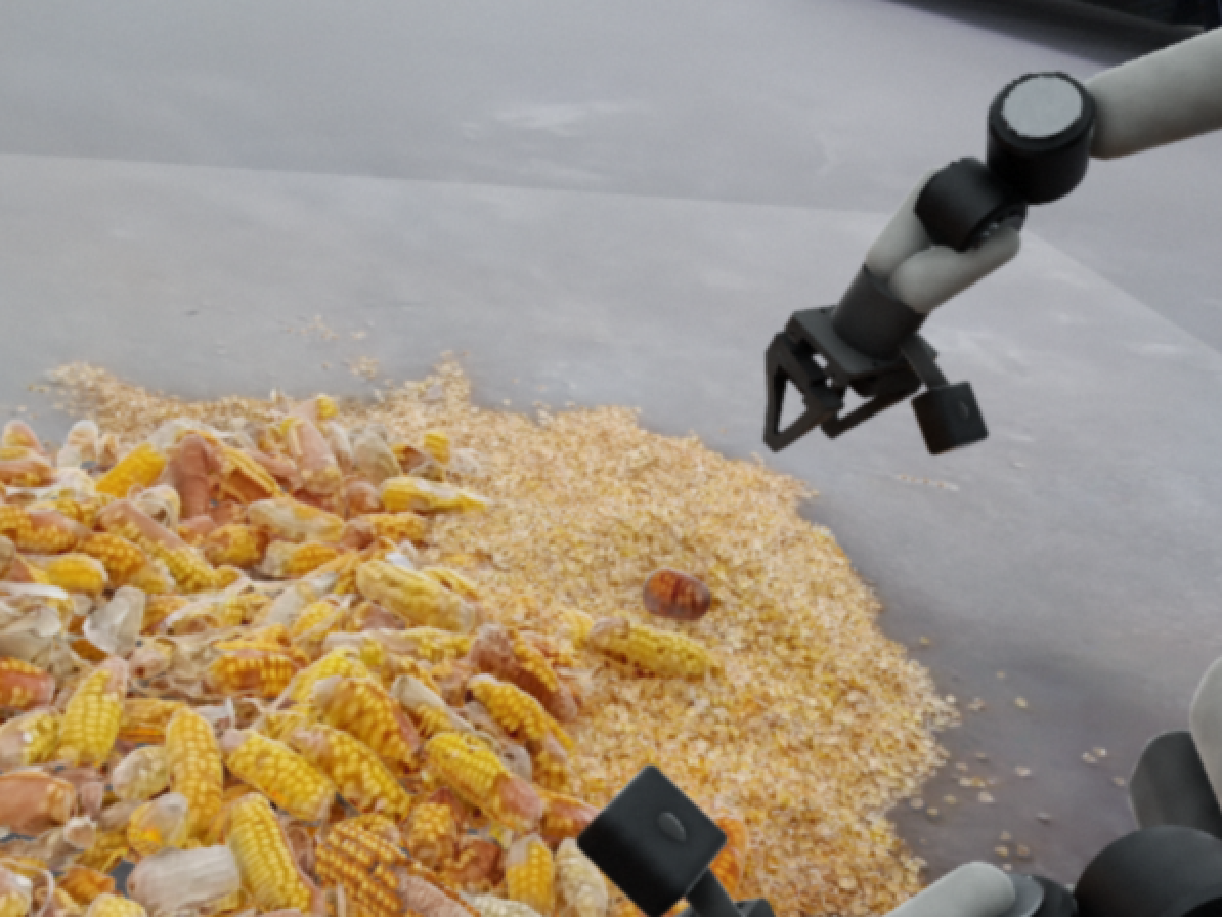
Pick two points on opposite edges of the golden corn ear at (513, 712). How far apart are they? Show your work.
Actual span ≈ 8.3 cm
Edge pixels: (468, 680), (571, 753)
Span in pixels = √((571 − 468)² + (753 − 680)²) = 126 px
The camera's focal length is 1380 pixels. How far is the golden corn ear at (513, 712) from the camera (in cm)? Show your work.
Distance from the camera = focal length × actual span / span in pixels = 1380 × 8.3 / 126 = 90.9 cm
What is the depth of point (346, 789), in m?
0.829
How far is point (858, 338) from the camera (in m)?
0.937
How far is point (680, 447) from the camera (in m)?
1.360
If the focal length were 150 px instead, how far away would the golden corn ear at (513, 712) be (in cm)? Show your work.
Distance from the camera = focal length × actual span / span in pixels = 150 × 8.3 / 126 = 9.9 cm
